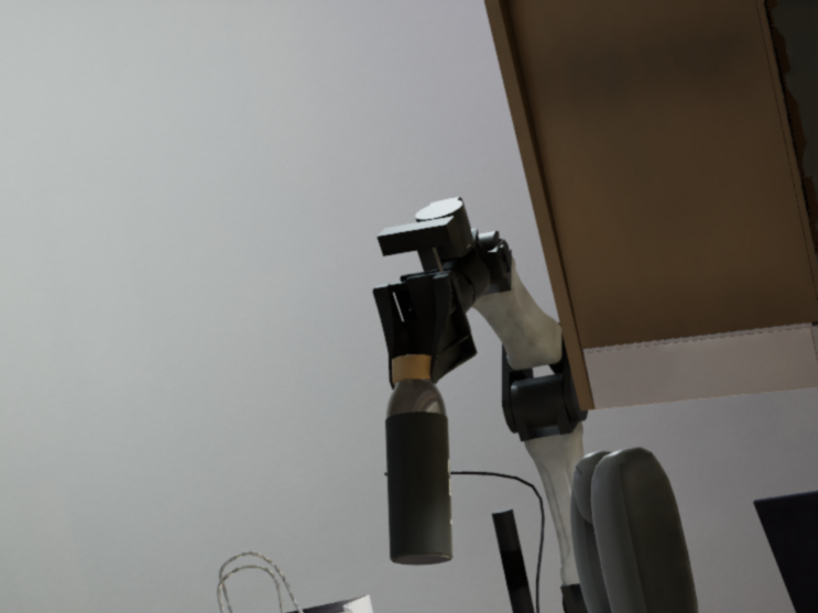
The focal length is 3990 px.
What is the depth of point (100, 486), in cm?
614.0
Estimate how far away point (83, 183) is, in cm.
616.2
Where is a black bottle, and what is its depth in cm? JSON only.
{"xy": [429, 504], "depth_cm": 444.0}
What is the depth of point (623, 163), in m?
3.744
